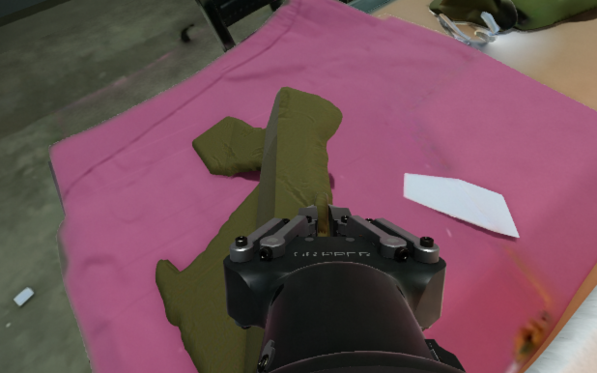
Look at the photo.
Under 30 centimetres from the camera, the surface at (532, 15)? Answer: no
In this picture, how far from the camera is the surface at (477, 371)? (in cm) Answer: ~24.1 centimetres
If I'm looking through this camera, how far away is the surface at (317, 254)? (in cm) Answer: ~12.6 centimetres
